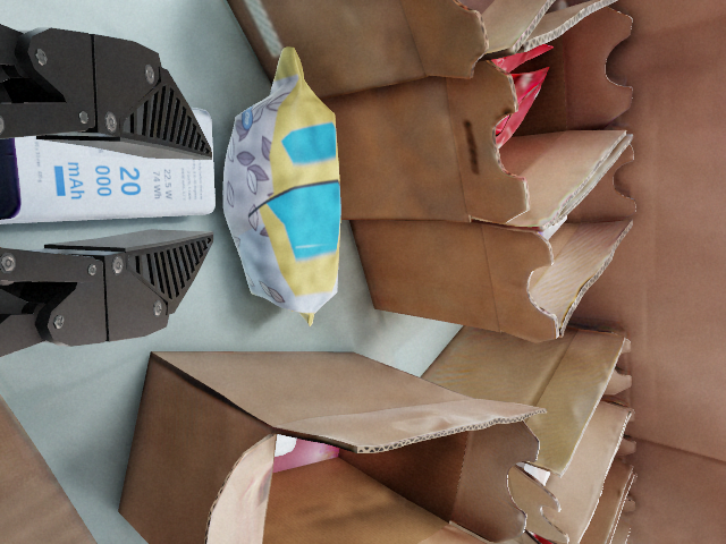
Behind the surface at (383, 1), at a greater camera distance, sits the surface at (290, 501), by 4.2 in.
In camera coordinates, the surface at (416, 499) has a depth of 16.7 in.
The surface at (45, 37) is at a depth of 4.1 in.
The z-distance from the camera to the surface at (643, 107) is 18.2 in.
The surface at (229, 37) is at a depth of 13.7 in.
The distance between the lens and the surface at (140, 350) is 12.9 in.
